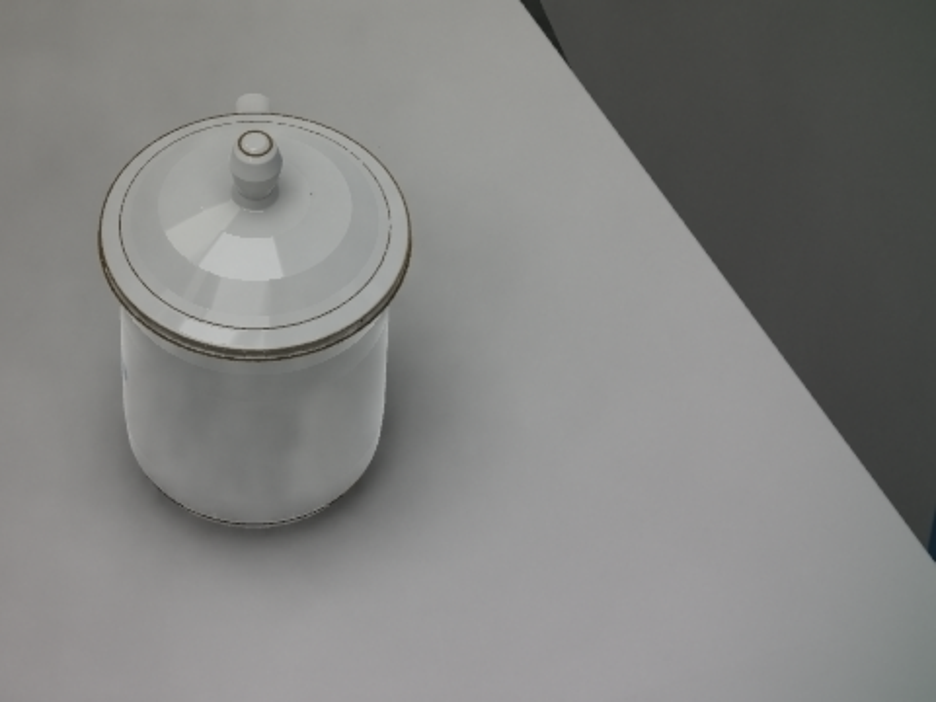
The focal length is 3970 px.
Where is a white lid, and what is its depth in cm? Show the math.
Position in the image: (234, 252)
Opposite edges: (99, 233), (411, 233)
Size in pixels = 411 - 99 = 312 px
Real size ≈ 9.0 cm
Distance from the camera = focal length * real size / size in pixels = 3970 * 9.0 / 312 = 114.5 cm
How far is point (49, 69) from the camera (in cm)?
132.8
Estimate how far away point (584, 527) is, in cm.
121.4
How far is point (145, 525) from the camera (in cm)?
121.2
